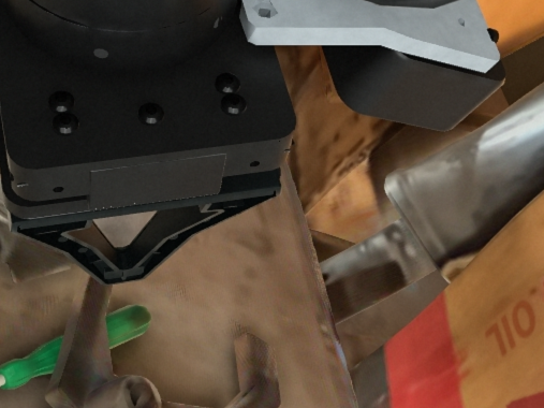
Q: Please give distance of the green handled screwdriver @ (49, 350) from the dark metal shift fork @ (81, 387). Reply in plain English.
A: The vector from the green handled screwdriver @ (49, 350) to the dark metal shift fork @ (81, 387) has a length of 3.2 cm.
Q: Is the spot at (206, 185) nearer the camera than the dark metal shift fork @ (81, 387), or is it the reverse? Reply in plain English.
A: Weighing the spot at (206, 185) against the dark metal shift fork @ (81, 387) for camera distance, the nearer is the spot at (206, 185).
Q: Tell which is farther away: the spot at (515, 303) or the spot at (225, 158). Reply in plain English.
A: When the spot at (515, 303) and the spot at (225, 158) are compared by camera distance, the farther is the spot at (515, 303).
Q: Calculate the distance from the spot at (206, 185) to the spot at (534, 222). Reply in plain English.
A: The distance separating the spot at (206, 185) and the spot at (534, 222) is roughly 100.5 cm.
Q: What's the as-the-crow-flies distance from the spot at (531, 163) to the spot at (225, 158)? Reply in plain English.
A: Straight-line distance, the spot at (531, 163) to the spot at (225, 158): 104.5 cm.
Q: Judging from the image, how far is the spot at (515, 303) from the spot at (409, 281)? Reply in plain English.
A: As the crow flies, the spot at (515, 303) to the spot at (409, 281) is 21.1 cm.
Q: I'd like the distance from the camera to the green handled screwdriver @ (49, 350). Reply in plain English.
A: The camera is separated from the green handled screwdriver @ (49, 350) by 59.6 cm.
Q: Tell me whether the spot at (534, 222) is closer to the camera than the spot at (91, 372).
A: No.
